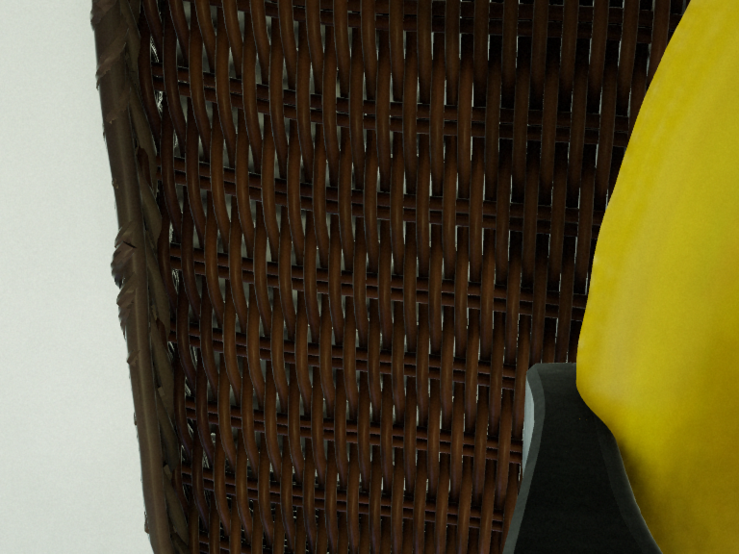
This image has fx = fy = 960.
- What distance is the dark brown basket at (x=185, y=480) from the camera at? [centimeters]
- 24.9 centimeters or so.
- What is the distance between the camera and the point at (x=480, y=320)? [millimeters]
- The camera is 216 millimeters from the point at (x=480, y=320).
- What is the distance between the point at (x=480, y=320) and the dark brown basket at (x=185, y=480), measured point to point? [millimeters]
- Straight line: 91 millimeters.
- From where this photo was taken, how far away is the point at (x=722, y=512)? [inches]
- About 3.5 inches from the camera.
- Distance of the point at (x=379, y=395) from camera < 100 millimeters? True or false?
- False
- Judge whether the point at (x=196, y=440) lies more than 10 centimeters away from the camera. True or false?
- True
